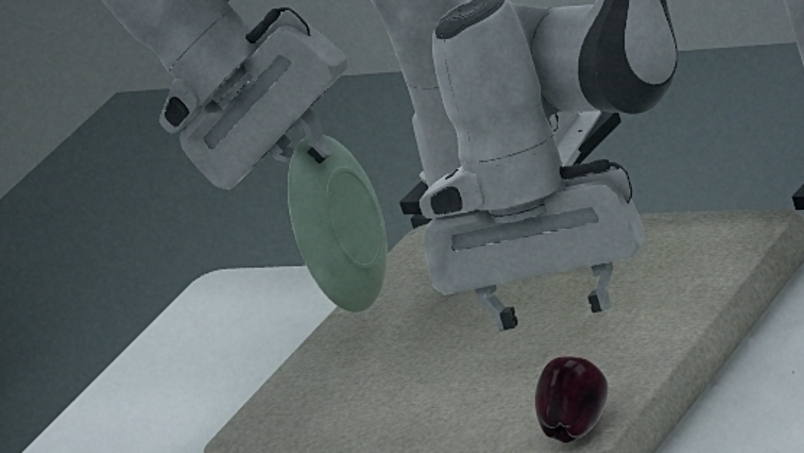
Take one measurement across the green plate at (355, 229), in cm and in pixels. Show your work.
Real size ~ 15.2 cm
Edges: (321, 163), (363, 311)
Apparent size = sqrt((363 - 321)**2 + (311 - 163)**2) = 154 px
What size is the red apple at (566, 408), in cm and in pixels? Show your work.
Real size ~ 7.8 cm
Edges: (556, 439), (583, 359)
Apparent size = sqrt((583 - 556)**2 + (439 - 359)**2) = 84 px
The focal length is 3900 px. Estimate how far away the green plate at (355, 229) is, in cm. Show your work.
Depth = focal length * real size / apparent size = 3900 * 15.2 / 154 = 384.9 cm
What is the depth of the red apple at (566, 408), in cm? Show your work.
Depth = focal length * real size / apparent size = 3900 * 7.8 / 84 = 362.1 cm
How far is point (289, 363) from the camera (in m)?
3.896
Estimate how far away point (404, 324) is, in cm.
388.9
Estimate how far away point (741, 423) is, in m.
3.615
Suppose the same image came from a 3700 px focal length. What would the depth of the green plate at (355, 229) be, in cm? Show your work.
Depth = focal length * real size / apparent size = 3700 * 15.2 / 154 = 365.2 cm
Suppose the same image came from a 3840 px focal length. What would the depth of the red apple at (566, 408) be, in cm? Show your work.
Depth = focal length * real size / apparent size = 3840 * 7.8 / 84 = 356.6 cm
